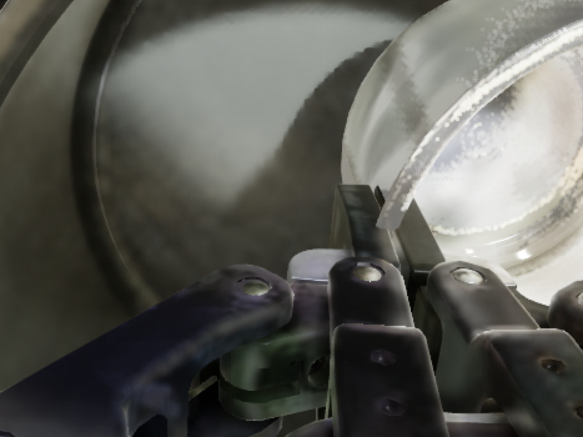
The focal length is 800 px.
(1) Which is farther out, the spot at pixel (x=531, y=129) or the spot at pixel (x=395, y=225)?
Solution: The spot at pixel (x=531, y=129)
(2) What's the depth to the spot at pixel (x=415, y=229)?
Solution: 15.1cm
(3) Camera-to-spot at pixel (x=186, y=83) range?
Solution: 25.4cm
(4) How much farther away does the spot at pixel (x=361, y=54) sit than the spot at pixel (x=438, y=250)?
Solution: 11.3cm
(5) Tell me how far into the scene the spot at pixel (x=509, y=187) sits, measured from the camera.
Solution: 24.3cm
